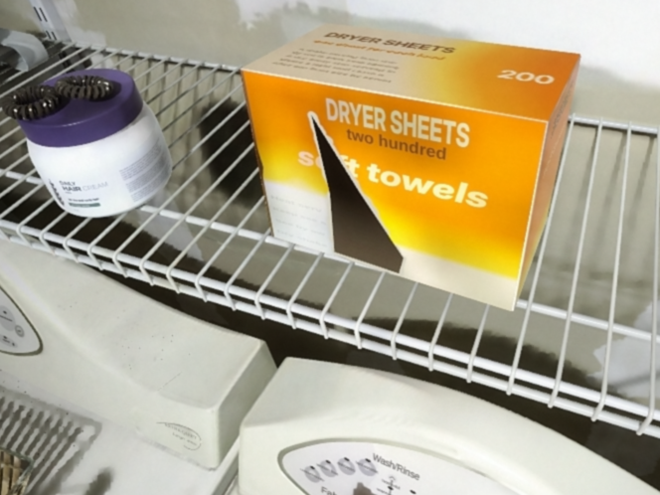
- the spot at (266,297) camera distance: 373 millimeters
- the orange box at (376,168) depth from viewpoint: 300 millimeters
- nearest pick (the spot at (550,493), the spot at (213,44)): The spot at (550,493)
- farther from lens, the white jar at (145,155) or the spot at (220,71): The spot at (220,71)
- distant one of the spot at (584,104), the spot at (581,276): The spot at (581,276)
